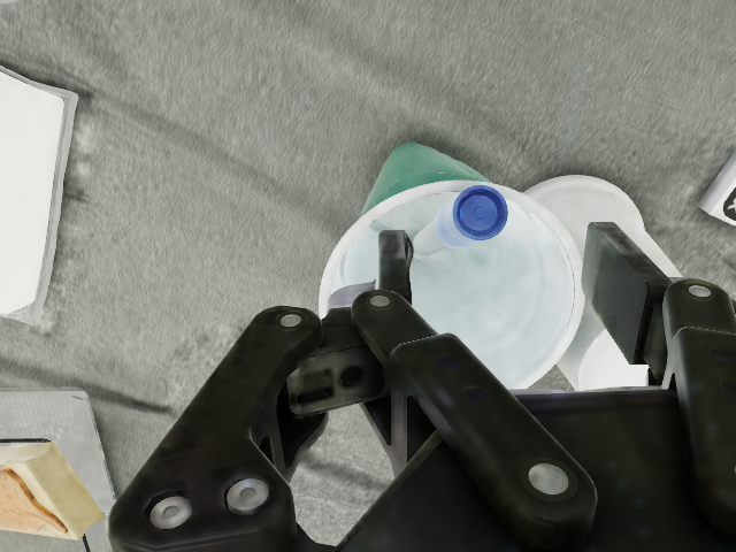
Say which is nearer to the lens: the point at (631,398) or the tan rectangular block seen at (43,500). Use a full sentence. Checking the point at (631,398) against the tan rectangular block seen at (43,500), the one with less depth is the point at (631,398).
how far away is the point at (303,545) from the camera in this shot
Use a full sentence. Looking through the camera, the point at (303,545) is about 8.2 cm away.
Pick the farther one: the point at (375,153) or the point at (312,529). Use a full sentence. Checking the point at (375,153) against the point at (312,529), the farther from the camera turns out to be the point at (312,529).
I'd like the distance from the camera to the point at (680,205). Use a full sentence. The camera's distance to the point at (680,205) comes out to 33.2 cm.
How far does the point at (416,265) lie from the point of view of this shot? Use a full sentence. Looking through the camera, the point at (416,265) is about 32.6 cm away.
